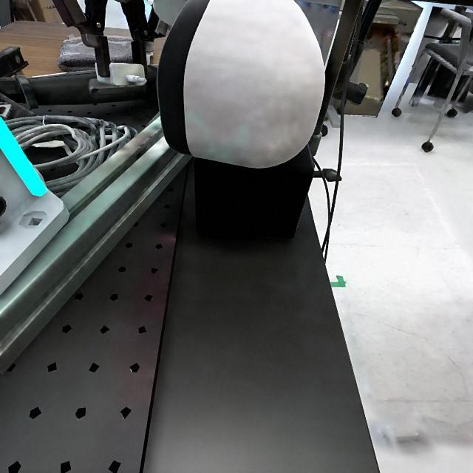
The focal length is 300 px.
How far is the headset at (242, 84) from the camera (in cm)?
17.0
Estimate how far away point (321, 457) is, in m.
0.177
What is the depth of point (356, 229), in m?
1.380
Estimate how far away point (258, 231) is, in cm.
28.0
